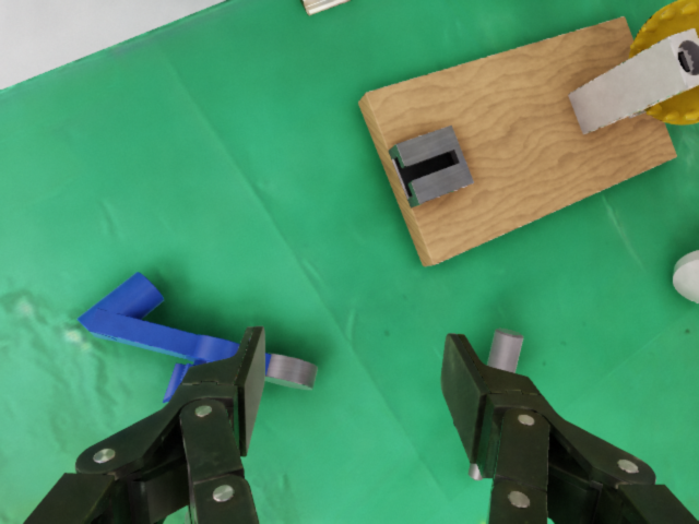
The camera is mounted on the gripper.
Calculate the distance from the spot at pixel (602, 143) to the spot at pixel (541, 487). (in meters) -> Approx. 0.253 m
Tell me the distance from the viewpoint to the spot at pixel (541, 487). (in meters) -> Approx. 0.092 m
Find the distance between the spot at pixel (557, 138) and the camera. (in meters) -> Approx. 0.277 m
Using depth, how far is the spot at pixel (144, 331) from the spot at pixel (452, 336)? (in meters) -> Approx. 0.125 m
